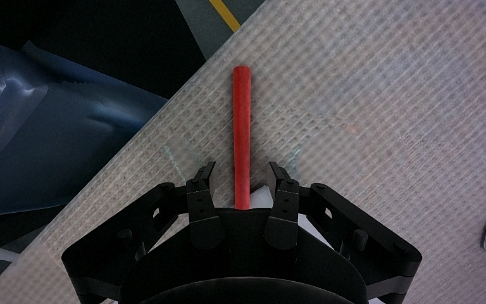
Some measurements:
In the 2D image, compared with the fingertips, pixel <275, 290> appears lower.
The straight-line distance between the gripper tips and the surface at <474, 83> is 24 centimetres.
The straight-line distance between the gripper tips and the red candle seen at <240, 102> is 6 centimetres.
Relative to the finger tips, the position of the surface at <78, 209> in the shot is lower.
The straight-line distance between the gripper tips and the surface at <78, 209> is 18 centimetres.
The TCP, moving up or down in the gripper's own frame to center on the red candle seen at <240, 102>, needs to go 6 centimetres up.
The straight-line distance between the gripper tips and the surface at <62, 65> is 34 centimetres.
